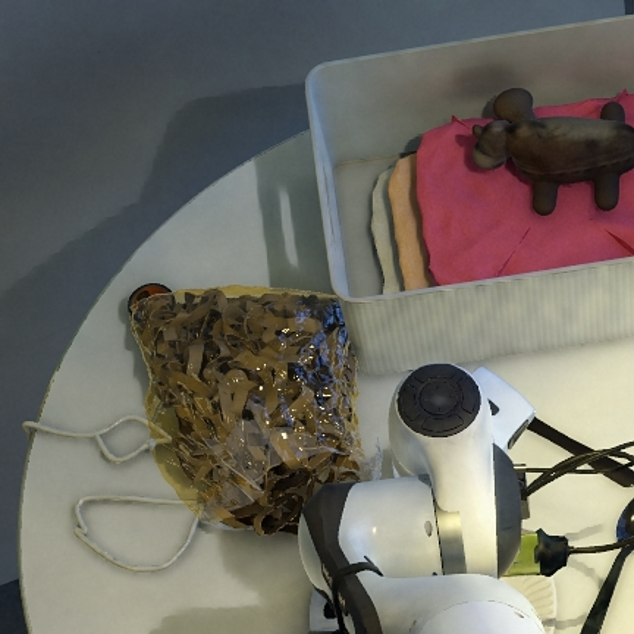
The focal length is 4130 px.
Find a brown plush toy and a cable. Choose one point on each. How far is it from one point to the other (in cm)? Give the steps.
Brown plush toy: pixel (595, 154), depth: about 382.8 cm
Cable: pixel (79, 520), depth: about 382.1 cm
Offset across the image: about 58.5 cm
Depth offset = 382.8 - 382.1 = 0.7 cm
Straight-line distance = sqrt(offset across the image^2 + depth offset^2) = sqrt(58.5^2 + 0.7^2) = 58.5 cm
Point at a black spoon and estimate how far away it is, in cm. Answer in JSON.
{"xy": [600, 599], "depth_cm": 373.4}
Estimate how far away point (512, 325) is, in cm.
382.4
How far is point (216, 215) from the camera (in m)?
3.987
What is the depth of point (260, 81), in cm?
434.4
